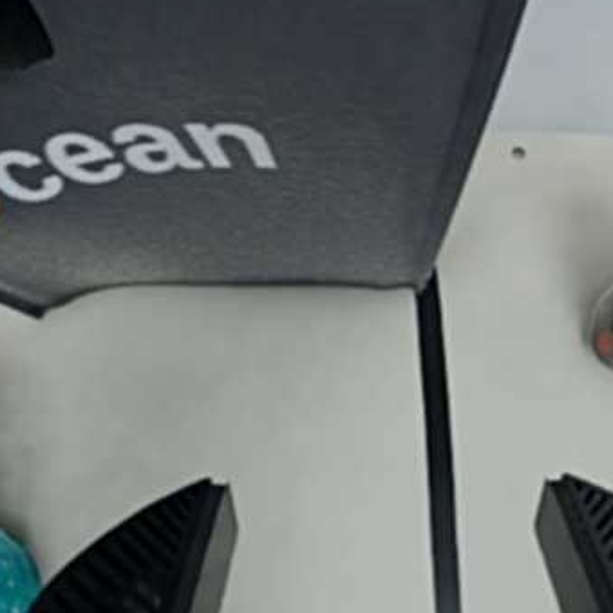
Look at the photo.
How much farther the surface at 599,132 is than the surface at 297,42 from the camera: 0.257 metres.
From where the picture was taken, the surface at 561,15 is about 0.249 metres away.
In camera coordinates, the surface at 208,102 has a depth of 0.139 metres.
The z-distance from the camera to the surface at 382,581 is 0.296 metres.
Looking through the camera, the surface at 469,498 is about 0.305 metres away.
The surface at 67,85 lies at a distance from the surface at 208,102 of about 0.044 metres.
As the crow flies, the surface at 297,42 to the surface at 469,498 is 0.291 metres.
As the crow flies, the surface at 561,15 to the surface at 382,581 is 0.374 metres.
